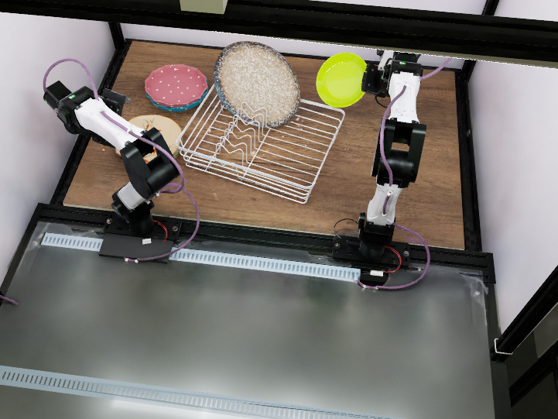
From where the picture was taken, the point at (207, 81) is about 1.86 meters away.
The distance of the white wire dish rack at pixel (227, 163) from the small lime green plate at pixel (349, 67) is about 0.43 meters.
In this image, the depth of the white wire dish rack at pixel (227, 163) is roughly 1.55 meters.
